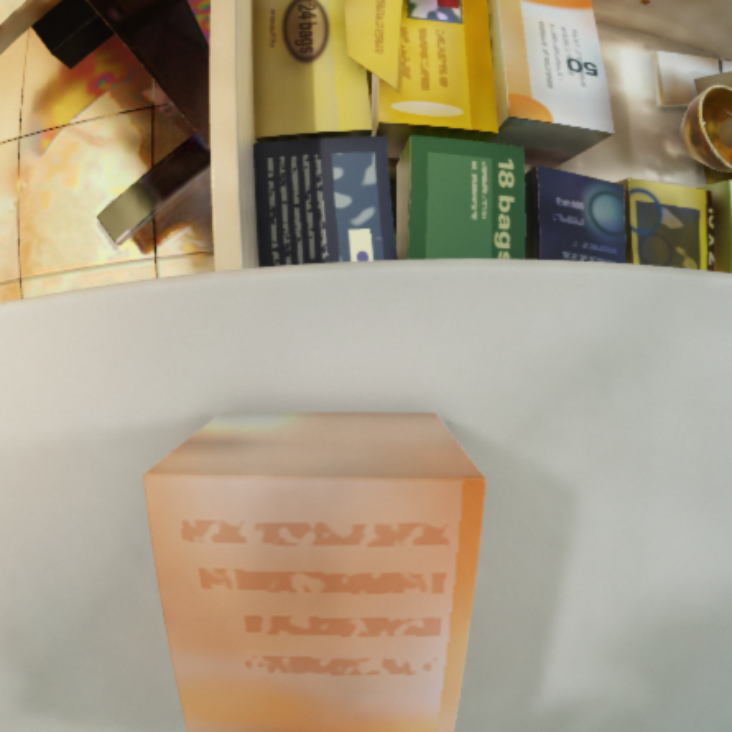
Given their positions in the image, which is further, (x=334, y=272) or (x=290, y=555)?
(x=334, y=272)

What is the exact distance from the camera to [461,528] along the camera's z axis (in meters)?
0.100

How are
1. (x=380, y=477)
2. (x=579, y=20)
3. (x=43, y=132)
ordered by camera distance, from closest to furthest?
(x=380, y=477), (x=579, y=20), (x=43, y=132)

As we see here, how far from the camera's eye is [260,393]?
0.162m

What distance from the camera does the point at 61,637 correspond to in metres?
0.168

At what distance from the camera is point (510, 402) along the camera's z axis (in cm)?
16.8

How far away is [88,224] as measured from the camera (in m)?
1.019

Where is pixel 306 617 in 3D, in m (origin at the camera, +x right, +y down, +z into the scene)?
(-0.012, 0.053, 0.101)

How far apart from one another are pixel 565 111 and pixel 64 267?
1095mm

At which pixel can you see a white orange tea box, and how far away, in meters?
(558, 66), 0.268 meters

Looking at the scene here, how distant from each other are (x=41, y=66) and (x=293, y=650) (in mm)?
1397

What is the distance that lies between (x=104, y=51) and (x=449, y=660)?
133.9cm

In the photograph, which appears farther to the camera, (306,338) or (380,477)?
(306,338)

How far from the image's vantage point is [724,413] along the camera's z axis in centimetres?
17.5

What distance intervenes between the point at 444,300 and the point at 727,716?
0.288 meters

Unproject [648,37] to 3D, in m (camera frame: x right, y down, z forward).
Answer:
(0.245, -0.289, 0.347)

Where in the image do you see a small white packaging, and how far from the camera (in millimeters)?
(670, 78), 341 millimeters

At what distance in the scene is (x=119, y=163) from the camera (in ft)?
3.308

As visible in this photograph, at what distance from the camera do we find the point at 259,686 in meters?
0.103

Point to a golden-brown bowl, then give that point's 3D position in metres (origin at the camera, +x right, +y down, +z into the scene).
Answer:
[698,138], at (0.254, -0.179, 0.321)
